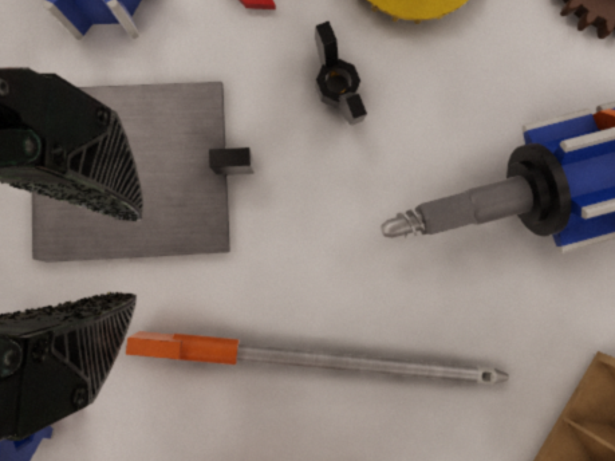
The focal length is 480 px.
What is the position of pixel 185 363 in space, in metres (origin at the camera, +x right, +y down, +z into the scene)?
(-0.070, 0.077, 0.279)

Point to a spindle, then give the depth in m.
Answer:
(231,351), 0.263 m

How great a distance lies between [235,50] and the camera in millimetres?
291

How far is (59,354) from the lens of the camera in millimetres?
129

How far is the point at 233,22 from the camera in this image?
292mm

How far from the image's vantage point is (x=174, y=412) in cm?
27.8

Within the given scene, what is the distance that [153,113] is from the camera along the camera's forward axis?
0.927 feet

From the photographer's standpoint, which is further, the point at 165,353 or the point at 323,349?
the point at 323,349

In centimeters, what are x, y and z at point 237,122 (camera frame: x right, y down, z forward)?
(-4.2, -6.4, 28.8)

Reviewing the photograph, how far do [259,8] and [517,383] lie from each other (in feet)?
0.889

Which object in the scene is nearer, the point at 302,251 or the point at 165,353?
the point at 165,353

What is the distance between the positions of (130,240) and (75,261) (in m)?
0.035

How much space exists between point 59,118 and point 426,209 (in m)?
0.178

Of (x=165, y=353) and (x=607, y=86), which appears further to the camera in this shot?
(x=607, y=86)

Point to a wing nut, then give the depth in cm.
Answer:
(330,52), 27.0 cm

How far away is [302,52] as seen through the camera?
0.292m

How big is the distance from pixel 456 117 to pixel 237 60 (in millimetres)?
136

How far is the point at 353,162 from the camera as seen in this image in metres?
0.289

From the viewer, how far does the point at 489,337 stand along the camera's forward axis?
28.6 centimetres
